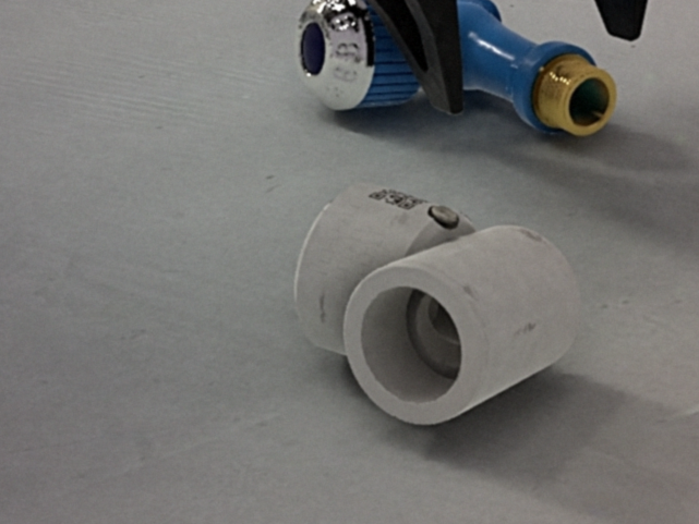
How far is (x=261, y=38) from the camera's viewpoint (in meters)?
0.663

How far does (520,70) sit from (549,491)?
213 mm

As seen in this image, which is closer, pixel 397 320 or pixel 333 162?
pixel 397 320

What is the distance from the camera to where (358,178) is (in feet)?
1.733

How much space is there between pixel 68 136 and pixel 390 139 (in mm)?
102

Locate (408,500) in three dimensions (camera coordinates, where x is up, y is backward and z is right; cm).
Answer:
(-4.8, -36.1, 1.2)

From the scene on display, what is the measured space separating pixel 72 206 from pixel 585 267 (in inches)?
5.84

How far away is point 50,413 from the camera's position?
39.9 centimetres

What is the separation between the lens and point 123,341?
43.2 cm

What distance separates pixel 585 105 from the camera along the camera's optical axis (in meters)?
0.553

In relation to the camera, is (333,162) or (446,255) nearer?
(446,255)

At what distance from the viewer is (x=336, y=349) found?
16.02 inches

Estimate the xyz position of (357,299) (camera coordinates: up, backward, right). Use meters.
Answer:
(-0.008, -0.378, 0.002)

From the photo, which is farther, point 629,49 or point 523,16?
point 523,16

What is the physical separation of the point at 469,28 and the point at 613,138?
62mm

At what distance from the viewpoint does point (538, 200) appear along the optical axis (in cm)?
50.8

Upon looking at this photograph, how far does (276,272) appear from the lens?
46.7 centimetres

